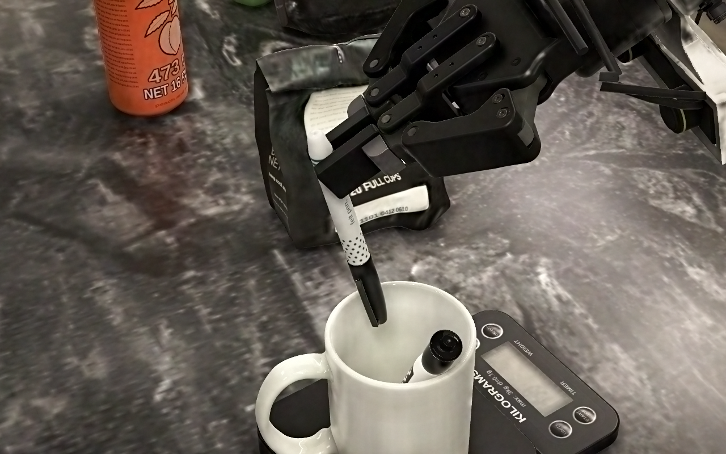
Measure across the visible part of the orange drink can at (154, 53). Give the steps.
Actual size ~ 6.5 cm
Edges: (103, 61), (183, 50)
Apparent size = sqrt((183 - 103)**2 + (61 - 50)**2) = 81 px
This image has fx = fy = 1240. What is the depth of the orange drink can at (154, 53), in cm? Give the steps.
Depth = focal length * actual size / apparent size = 1240 * 6.5 / 81 = 99.5 cm
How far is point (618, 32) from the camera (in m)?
0.558
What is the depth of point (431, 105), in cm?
57.8
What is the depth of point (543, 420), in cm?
76.2
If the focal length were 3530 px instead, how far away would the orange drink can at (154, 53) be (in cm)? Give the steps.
Depth = focal length * actual size / apparent size = 3530 * 6.5 / 81 = 283.3 cm
